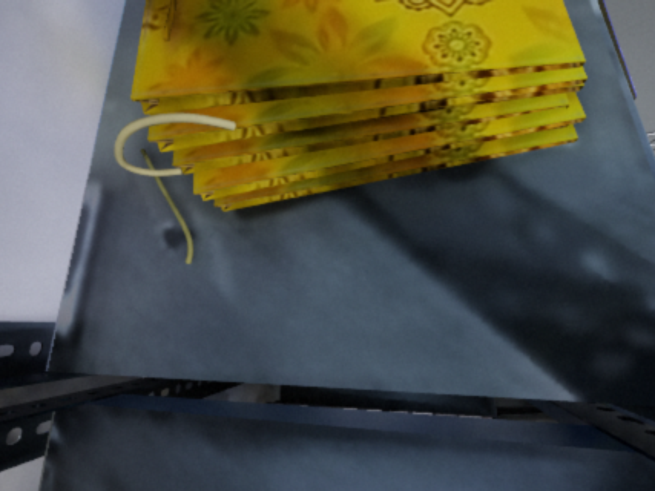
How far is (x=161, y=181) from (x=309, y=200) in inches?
4.95

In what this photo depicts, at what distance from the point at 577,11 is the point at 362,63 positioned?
131 mm

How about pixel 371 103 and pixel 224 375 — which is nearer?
pixel 371 103

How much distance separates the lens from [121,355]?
7.42 inches

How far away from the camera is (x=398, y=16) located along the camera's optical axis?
0.461ft

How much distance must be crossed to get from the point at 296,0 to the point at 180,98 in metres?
0.08

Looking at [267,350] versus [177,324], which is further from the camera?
[177,324]

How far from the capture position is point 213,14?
0.14 m

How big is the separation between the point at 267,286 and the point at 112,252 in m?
0.14

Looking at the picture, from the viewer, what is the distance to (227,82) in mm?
131

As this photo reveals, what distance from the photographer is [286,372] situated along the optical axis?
0.512ft

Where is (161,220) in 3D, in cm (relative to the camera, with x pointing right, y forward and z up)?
(-12.8, 20.8, 1.9)

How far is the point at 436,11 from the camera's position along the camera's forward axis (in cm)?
14.1

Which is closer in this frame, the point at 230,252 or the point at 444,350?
the point at 444,350

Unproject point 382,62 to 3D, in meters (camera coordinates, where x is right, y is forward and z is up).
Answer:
(0.025, 0.133, 0.086)

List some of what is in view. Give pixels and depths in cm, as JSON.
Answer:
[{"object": "yellow patterned bag", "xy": [324, 106], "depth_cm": 13.6}]

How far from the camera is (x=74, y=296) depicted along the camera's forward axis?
0.703 feet

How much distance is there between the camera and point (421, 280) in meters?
0.15
